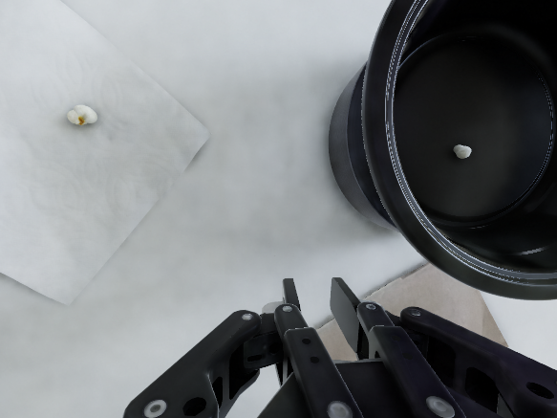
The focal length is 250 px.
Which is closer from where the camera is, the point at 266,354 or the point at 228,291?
the point at 266,354

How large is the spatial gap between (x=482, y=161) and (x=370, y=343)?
140mm

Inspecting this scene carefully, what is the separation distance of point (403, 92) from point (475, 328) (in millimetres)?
215

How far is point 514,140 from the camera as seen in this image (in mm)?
158

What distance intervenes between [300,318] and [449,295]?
0.18 m

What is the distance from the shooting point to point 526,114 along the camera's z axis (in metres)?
0.16

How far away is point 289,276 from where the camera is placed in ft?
0.69

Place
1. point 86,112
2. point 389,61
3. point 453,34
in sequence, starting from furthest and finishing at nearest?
point 86,112 > point 453,34 > point 389,61

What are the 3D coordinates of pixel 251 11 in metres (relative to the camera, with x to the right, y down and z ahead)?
(-0.020, -0.153, 0.191)

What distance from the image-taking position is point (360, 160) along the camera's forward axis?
0.16m

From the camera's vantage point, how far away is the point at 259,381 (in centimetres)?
21.8

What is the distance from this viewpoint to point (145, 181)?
197 millimetres

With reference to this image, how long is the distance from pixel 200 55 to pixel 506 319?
0.35 metres

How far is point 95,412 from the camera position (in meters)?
0.21

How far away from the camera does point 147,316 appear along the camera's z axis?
0.682 ft

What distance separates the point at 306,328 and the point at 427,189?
0.12m

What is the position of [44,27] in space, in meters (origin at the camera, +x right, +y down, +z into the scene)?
(-0.164, -0.127, 0.178)

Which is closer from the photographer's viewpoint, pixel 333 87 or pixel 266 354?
pixel 266 354

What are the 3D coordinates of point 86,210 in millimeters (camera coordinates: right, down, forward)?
(-146, 1, 197)

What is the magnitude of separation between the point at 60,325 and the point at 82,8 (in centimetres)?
24.1

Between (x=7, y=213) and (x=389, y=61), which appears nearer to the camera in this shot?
(x=389, y=61)

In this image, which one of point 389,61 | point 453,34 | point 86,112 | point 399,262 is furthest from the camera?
point 399,262

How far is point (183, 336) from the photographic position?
0.692 feet
